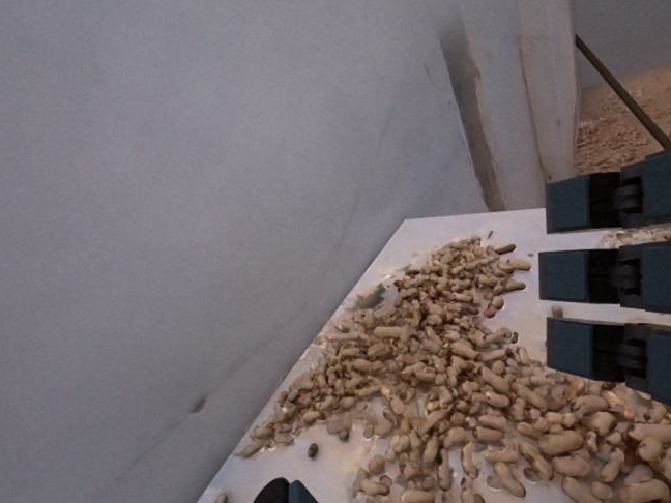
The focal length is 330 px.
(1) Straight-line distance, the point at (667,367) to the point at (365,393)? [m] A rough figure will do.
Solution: 0.42
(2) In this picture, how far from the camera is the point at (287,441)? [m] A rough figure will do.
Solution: 0.49
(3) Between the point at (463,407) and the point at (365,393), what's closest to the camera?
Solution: point at (463,407)
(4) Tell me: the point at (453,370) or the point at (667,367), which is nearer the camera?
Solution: point at (667,367)
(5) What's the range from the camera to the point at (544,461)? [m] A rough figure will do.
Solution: 0.34
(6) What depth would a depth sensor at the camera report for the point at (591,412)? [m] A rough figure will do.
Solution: 0.36
